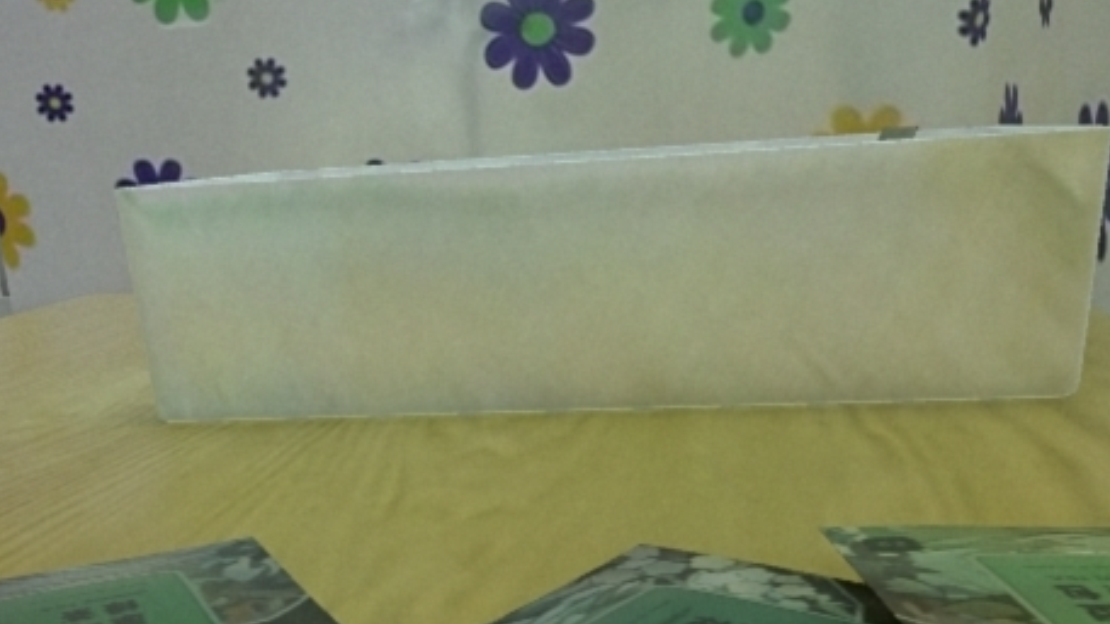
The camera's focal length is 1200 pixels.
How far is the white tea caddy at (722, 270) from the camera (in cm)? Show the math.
Actual span ≈ 29.9 cm
Opposite edges: (133, 287), (1095, 260)
Span in the image = √((1095 − 133)² + (287 − 260)²) = 962 px
Distance = focal length × actual span / span in the image = 1200 × 29.9 / 962 = 37.3 cm
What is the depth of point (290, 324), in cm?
39.4
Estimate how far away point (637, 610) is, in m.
0.212
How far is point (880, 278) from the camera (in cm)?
36.1
